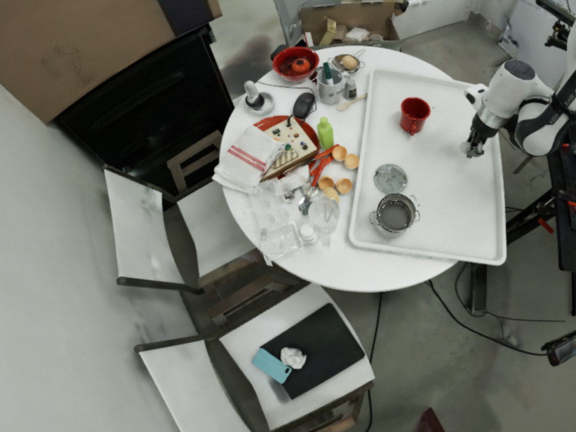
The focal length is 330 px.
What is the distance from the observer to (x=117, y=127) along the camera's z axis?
1.173m

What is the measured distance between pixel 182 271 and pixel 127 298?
2.110 ft

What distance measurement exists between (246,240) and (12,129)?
3.113ft

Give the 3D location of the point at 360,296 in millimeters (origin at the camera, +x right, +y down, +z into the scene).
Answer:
(343, 384, 1511)

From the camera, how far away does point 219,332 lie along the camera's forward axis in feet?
3.872

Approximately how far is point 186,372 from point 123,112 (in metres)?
0.955

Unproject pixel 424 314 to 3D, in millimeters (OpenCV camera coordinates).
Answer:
(647, 472, 1431)

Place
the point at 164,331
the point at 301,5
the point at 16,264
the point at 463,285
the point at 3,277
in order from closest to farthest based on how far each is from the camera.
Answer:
the point at 3,277 → the point at 16,264 → the point at 164,331 → the point at 301,5 → the point at 463,285

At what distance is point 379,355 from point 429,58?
76.81 inches

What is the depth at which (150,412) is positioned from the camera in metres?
0.767

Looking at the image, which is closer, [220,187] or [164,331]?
[164,331]

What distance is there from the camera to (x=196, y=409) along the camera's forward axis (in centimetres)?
81.9

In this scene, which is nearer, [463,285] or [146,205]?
[146,205]

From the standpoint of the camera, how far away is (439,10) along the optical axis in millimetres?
1921

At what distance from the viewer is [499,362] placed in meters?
1.276

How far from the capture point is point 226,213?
1349 millimetres

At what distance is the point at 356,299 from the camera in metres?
1.508
